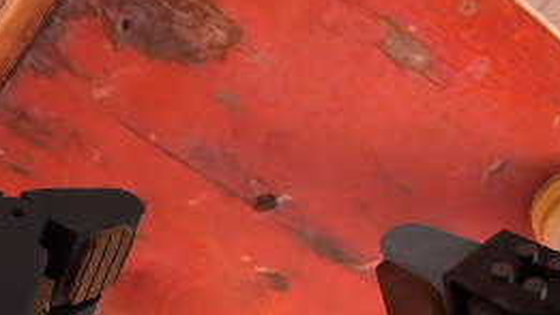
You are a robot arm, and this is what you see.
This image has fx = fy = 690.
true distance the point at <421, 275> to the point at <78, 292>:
2.8 inches.
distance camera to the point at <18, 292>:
4.5 inches.
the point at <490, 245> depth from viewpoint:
5.5 inches.
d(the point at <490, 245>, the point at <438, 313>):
0.7 inches.
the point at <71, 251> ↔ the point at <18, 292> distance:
1.0 inches.
